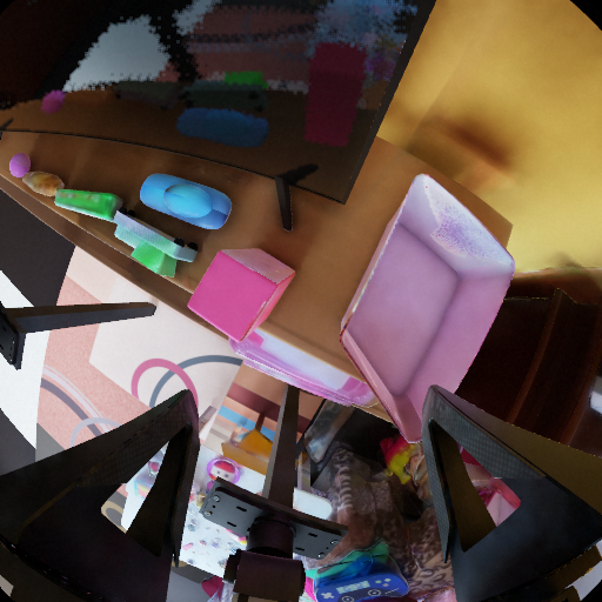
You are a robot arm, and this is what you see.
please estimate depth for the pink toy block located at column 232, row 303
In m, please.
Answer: 0.224
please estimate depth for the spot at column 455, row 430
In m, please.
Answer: 0.069
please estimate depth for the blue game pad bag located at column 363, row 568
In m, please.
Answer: 0.454
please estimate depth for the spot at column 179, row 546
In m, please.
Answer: 0.062
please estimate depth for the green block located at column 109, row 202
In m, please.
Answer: 0.305
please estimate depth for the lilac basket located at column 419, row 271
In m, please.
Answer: 0.331
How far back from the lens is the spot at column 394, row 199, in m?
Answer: 0.333
